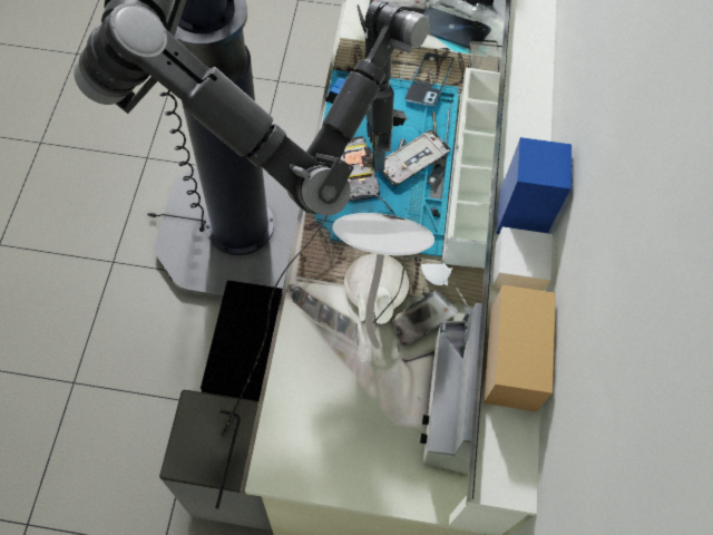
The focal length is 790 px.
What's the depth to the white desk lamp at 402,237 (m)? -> 1.39 metres.
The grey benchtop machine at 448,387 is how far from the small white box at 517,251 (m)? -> 0.27 metres.
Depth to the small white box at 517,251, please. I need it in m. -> 1.34 metres.
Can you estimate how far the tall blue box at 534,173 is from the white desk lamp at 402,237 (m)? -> 0.25 metres.
